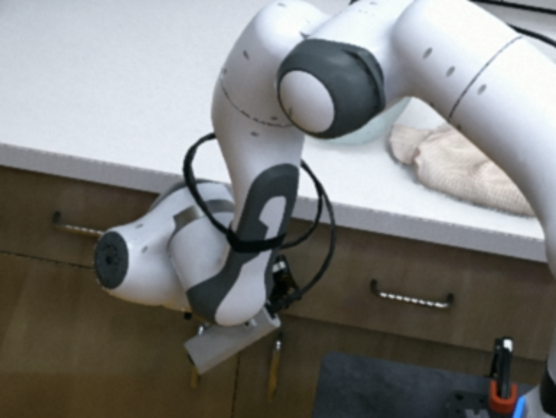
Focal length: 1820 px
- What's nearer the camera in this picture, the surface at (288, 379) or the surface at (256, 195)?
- the surface at (256, 195)
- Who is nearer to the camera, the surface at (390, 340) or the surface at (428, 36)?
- the surface at (428, 36)
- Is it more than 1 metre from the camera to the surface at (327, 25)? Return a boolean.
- true
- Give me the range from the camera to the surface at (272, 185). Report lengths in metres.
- ~1.97 metres
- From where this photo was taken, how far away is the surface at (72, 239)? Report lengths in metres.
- ~2.46 metres
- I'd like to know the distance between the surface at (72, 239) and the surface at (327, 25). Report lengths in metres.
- ~0.75 metres
